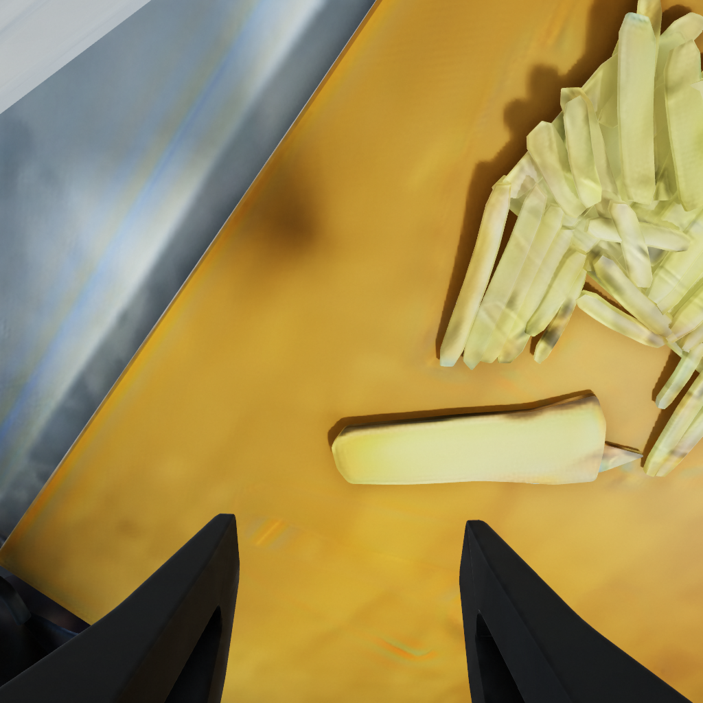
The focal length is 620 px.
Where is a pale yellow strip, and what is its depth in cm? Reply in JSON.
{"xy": [638, 109], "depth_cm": 13.3}
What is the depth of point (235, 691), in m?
0.24
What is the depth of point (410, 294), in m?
0.17
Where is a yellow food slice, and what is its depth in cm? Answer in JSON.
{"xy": [564, 440], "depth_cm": 17.6}
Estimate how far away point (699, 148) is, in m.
0.14
